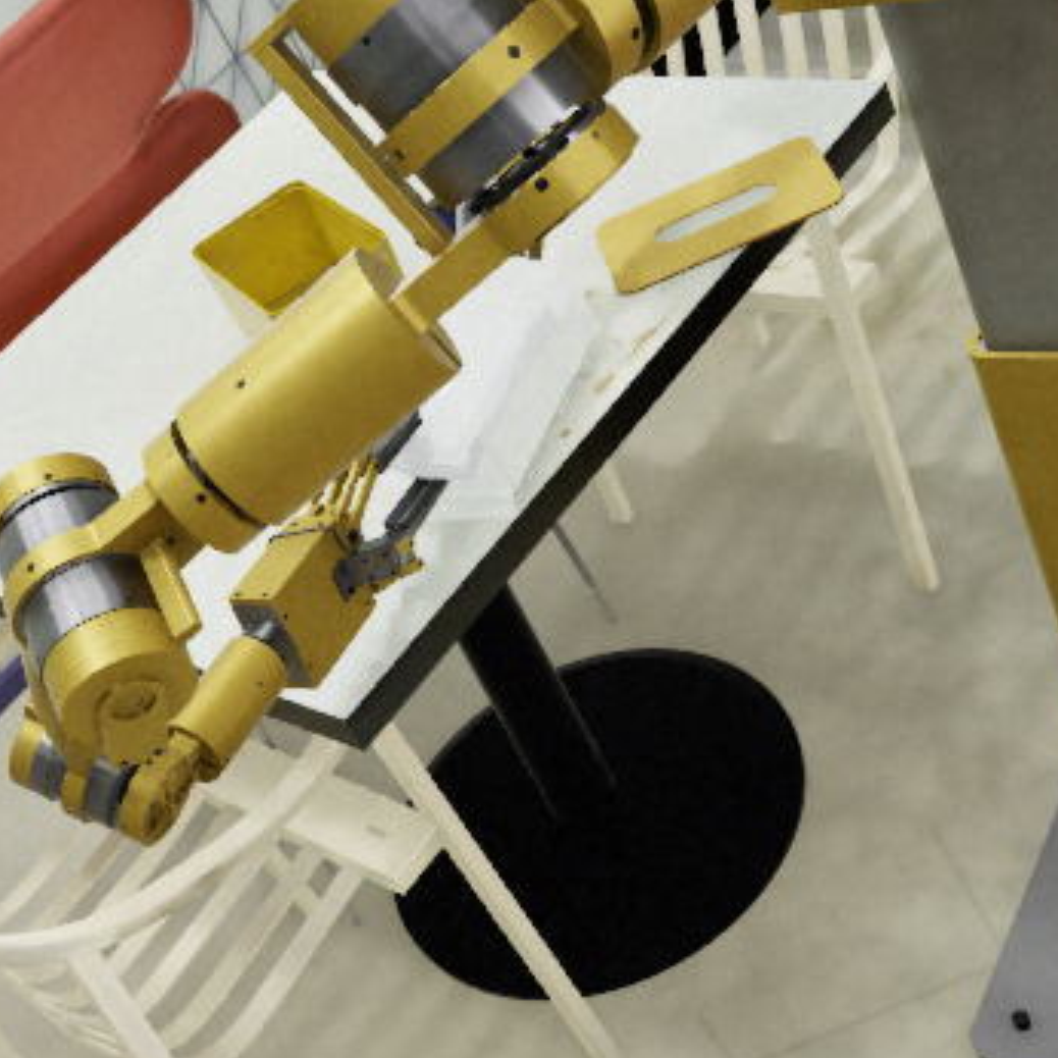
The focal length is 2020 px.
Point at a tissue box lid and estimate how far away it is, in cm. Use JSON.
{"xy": [808, 191], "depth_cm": 172.4}
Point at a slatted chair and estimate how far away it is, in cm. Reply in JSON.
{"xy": [808, 295], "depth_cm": 220.2}
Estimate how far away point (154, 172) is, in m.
2.306
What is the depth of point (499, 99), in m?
0.942
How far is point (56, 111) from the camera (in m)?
2.172
